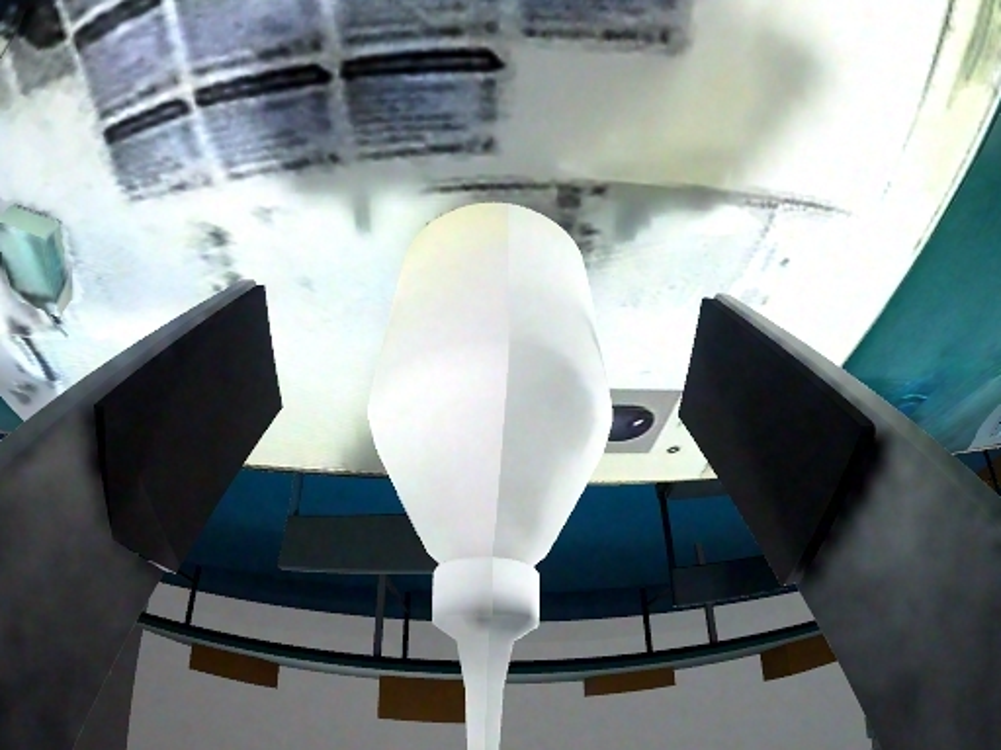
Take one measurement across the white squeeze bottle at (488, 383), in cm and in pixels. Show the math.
True size ≈ 6.4 cm
Endpoints: (373, 381), (607, 386)
Size in pixels = √((607 − 373)² + (386 − 381)²) = 234 px
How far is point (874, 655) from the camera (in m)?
0.04
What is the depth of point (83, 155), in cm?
13.2
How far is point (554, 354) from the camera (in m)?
0.12
